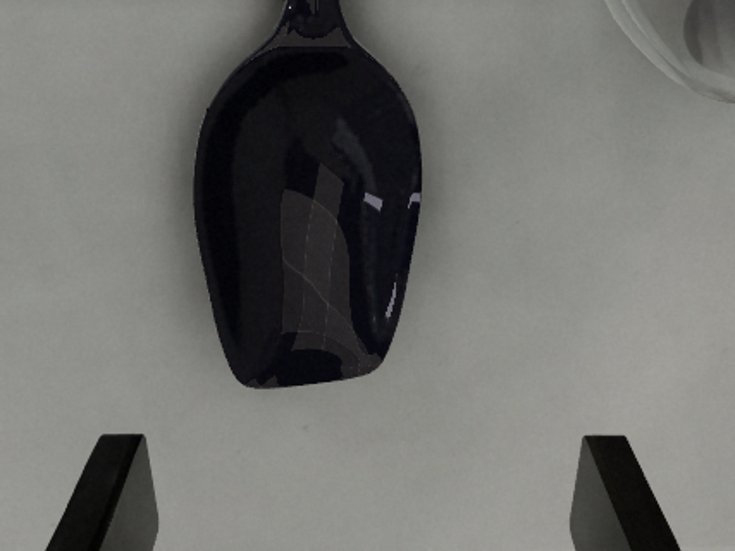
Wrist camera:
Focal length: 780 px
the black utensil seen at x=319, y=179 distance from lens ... 19.5 centimeters
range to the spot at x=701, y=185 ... 24.5 centimeters
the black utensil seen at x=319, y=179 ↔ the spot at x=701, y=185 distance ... 12.6 centimeters
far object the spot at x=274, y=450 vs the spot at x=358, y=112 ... the spot at x=274, y=450
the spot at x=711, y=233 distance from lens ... 26.0 centimeters
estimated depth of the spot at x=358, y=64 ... 17.3 centimeters
